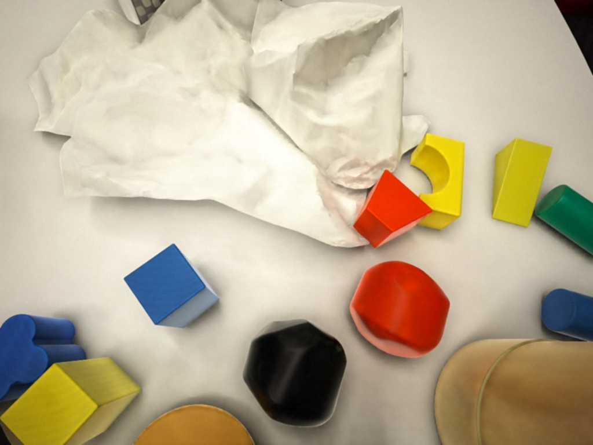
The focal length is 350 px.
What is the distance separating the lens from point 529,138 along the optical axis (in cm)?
29.9

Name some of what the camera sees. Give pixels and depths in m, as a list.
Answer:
- blue rectangular block (163, 280): 0.173 m
- yellow wedge block (511, 172): 0.266 m
- green cylinder block (567, 210): 0.249 m
- crumpled white sheet (346, 128): 0.226 m
- red block (409, 329): 0.188 m
- black faceted block (302, 391): 0.171 m

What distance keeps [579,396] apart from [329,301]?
0.449ft

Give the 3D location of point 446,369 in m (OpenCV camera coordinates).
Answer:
(0.097, 0.095, 0.224)

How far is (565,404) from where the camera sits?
13.3cm

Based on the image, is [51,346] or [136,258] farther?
[136,258]

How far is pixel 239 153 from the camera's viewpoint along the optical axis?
0.24 m

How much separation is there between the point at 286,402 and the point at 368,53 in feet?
0.71

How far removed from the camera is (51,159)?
0.827 ft

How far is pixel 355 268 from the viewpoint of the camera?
24.7cm

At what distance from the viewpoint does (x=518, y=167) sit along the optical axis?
10.46 inches

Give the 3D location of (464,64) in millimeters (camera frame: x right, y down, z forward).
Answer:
(156, -147, 320)

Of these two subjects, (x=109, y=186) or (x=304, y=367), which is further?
(x=109, y=186)

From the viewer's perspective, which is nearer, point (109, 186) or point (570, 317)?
point (109, 186)

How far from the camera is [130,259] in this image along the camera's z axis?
23.4cm

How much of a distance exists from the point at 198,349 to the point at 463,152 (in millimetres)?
228

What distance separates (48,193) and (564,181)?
15.81 inches

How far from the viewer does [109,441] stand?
0.20 meters
